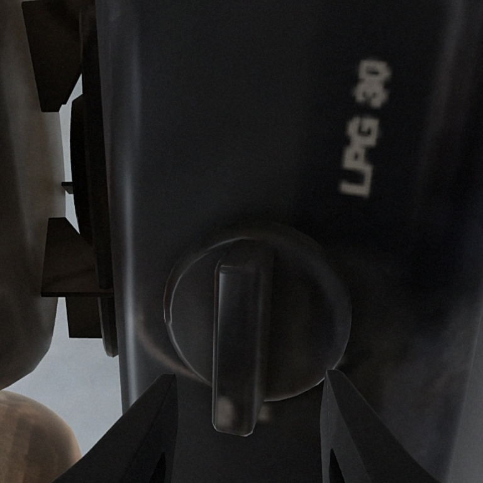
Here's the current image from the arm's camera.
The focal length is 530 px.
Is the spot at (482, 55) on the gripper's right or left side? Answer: Should be right.
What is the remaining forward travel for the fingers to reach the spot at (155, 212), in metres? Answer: 0.045 metres along the approach axis.
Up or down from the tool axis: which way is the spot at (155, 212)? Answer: The gripper should go up.
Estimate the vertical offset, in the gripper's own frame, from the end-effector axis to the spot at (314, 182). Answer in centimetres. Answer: Move the gripper 3.0 centimetres up.
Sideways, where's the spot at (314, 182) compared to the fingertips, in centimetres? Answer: That's 1.5 centimetres right.
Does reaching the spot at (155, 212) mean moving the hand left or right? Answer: I'm going with left.
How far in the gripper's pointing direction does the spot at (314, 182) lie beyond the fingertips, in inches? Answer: Something like 1.7 inches.
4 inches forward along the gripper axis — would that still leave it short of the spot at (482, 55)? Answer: Nope
